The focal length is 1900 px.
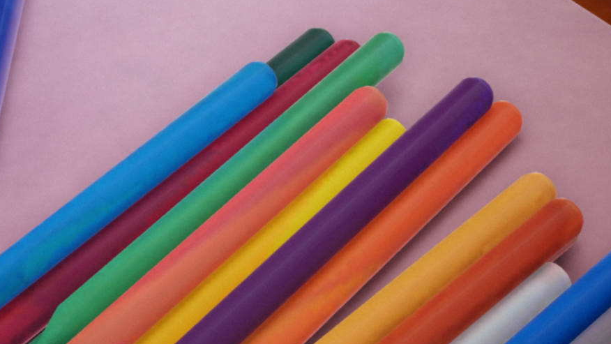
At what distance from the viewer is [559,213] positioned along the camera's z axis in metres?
0.38

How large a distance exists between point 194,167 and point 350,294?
5.2 centimetres

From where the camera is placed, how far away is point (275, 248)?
394 mm

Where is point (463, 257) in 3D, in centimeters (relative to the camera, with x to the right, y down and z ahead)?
(3.1, 1.7, 37.4)

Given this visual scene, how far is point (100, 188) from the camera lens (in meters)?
0.40

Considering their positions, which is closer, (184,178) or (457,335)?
(457,335)

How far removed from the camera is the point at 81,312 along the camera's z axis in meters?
0.37

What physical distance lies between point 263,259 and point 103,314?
0.04m

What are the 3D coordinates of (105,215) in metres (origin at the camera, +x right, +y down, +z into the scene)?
(-0.042, 0.009, 0.400)

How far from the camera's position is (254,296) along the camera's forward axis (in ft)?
1.21

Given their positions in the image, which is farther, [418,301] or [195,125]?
[195,125]

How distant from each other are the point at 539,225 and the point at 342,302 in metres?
0.04

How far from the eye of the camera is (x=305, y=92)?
437mm

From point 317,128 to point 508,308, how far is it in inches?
2.56

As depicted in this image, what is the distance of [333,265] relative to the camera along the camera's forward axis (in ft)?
1.26

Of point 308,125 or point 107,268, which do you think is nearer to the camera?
point 107,268

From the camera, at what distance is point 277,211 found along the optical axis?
397 millimetres
